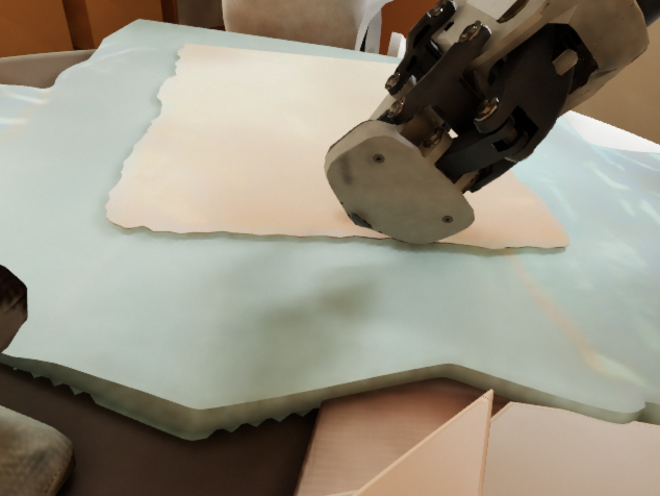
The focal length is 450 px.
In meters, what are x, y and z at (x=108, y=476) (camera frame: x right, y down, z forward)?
(-0.061, 0.064, 0.128)

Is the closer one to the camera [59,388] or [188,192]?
[59,388]

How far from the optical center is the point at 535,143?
14.4 centimetres

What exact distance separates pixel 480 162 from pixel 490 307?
2.59 inches

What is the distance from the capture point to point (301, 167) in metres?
0.262

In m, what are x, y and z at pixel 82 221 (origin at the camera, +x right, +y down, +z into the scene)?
(-0.108, -0.012, 0.206)

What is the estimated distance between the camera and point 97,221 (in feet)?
0.678

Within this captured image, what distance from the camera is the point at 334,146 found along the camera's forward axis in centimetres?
17.4

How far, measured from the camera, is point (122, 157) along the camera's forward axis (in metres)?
0.253

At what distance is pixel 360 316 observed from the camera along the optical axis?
0.569 feet

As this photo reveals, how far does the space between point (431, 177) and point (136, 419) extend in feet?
0.413

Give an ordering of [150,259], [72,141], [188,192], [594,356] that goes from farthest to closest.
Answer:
[72,141] > [188,192] > [150,259] > [594,356]

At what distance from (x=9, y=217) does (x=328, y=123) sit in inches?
7.53

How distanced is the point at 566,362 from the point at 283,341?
4.05 inches

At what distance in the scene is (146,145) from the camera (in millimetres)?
262

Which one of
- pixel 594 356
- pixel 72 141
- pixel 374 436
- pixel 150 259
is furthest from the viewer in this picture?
pixel 72 141

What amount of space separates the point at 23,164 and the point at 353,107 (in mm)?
212

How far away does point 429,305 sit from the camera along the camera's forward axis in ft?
0.599

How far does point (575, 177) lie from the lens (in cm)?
29.7

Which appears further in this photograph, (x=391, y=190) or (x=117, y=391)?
(x=391, y=190)

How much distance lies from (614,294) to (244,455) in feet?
0.551

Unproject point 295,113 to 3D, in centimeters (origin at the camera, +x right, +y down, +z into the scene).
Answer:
(-2.4, -9.5, 32.3)
